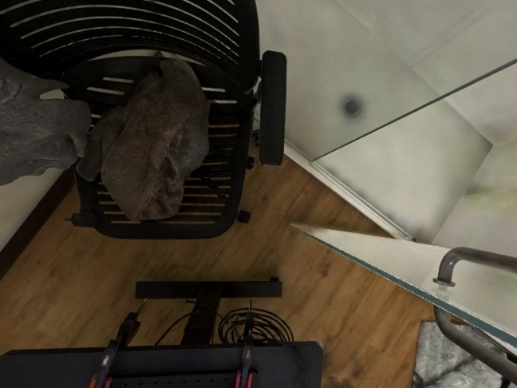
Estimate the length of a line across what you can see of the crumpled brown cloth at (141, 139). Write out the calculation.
Actual size ≈ 30.2 cm
Opposite edges: (138, 96), (147, 219)
Size in pixels = √((147 - 138)² + (219 - 96)²) = 123 px
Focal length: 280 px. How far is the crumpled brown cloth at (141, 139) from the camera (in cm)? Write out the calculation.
Depth = focal length · actual size / size in pixels = 280 · 30.2 / 123 = 68.7 cm
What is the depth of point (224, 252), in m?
1.272
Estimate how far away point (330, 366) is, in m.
1.400
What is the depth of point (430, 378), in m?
1.510
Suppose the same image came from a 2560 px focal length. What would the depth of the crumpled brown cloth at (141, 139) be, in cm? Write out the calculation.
Depth = focal length · actual size / size in pixels = 2560 · 30.2 / 123 = 628.6 cm
